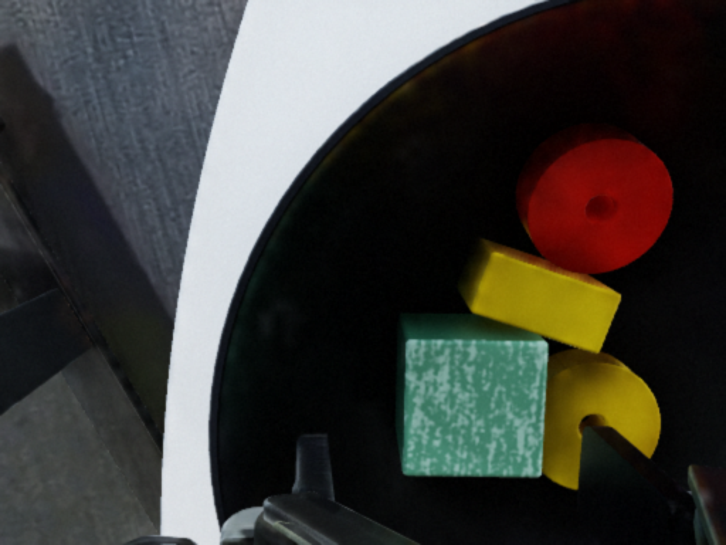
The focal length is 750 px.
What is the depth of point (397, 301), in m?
0.202
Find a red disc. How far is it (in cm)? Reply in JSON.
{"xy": [542, 190], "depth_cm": 17.7}
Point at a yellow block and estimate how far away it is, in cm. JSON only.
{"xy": [496, 281], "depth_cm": 17.2}
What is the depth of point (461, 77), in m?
0.153
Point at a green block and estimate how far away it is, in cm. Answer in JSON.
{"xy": [485, 396], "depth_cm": 17.2}
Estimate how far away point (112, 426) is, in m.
0.891
